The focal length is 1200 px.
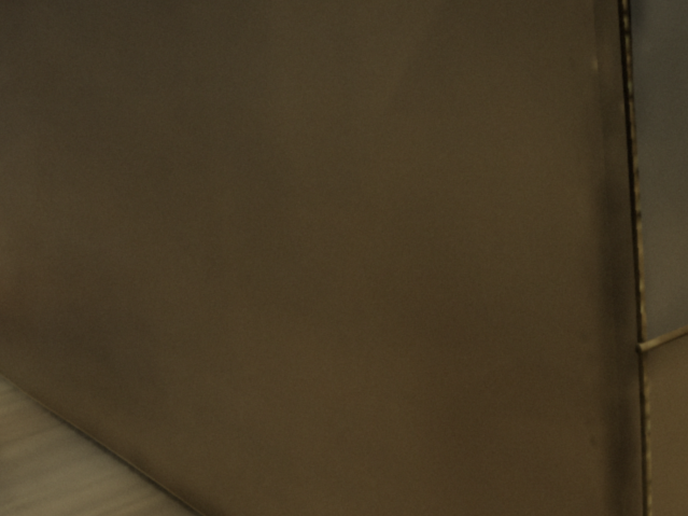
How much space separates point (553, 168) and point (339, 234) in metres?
0.040

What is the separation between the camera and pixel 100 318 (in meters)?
0.228

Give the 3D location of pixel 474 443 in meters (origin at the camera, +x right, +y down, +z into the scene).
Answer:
(0.015, 0.022, 0.141)

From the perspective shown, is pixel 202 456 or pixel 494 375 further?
pixel 202 456

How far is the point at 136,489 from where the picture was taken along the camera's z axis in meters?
0.227

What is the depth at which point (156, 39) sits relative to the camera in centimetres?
18.2

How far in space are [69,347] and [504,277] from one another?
0.454ft

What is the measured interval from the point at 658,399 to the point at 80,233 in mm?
134

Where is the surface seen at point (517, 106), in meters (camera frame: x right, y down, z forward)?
(0.018, -0.015, 0.121)

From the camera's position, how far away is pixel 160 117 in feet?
0.613

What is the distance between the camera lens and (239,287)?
178 mm

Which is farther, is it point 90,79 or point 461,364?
point 90,79

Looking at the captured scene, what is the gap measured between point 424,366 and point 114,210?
0.085 metres

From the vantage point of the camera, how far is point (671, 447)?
12.5cm

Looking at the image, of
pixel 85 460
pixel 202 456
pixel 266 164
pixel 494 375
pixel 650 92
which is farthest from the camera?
pixel 85 460

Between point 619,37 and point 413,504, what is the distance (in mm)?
70

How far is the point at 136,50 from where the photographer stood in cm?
18.9

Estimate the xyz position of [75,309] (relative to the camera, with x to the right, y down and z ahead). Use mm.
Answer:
(-53, 10, 238)

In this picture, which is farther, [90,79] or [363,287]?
[90,79]

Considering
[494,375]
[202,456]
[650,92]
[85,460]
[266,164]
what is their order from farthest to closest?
[85,460], [202,456], [266,164], [494,375], [650,92]

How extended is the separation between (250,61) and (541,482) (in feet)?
0.223

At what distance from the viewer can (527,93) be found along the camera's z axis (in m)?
0.120

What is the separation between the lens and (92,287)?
0.228 metres
